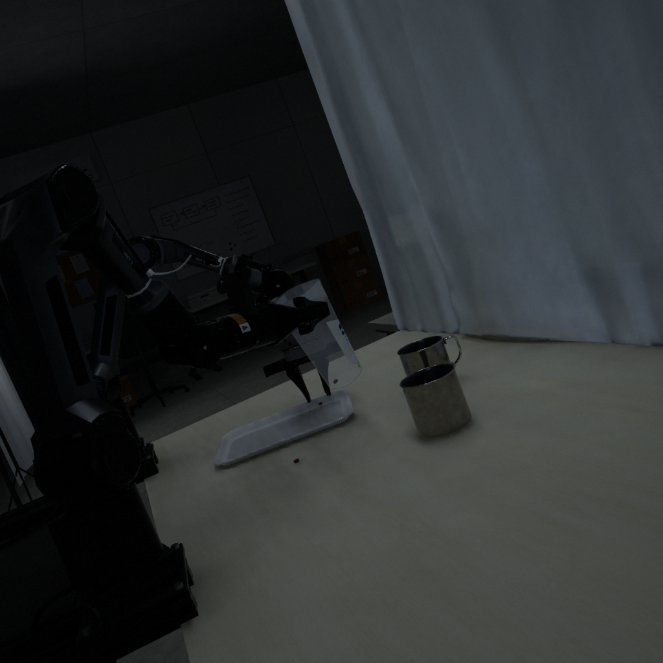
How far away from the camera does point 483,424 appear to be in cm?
86.6

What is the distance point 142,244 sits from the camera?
3.773 feet

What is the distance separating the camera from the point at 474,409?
0.933m

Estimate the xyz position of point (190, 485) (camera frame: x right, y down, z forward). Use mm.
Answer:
(-236, 258, 1075)

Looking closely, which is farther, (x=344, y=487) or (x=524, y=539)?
(x=344, y=487)

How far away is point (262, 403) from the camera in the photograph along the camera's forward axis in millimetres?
1464

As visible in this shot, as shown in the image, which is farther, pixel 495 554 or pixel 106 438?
pixel 106 438

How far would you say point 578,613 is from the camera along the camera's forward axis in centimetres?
46.1

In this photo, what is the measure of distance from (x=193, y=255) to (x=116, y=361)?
25.9cm

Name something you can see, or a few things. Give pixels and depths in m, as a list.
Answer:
- steel mug [434, 410]: 0.869 m
- white tray [269, 427]: 1.235 m

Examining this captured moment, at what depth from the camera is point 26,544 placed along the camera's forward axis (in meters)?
1.081

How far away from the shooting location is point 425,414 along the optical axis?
876mm

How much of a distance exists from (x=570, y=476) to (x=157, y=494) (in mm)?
709

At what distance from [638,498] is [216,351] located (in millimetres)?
524

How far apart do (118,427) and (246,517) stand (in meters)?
0.272

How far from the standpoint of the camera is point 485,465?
745 millimetres

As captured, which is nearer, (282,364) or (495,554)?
(495,554)

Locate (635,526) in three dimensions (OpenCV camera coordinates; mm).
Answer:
(252, 161, 534)
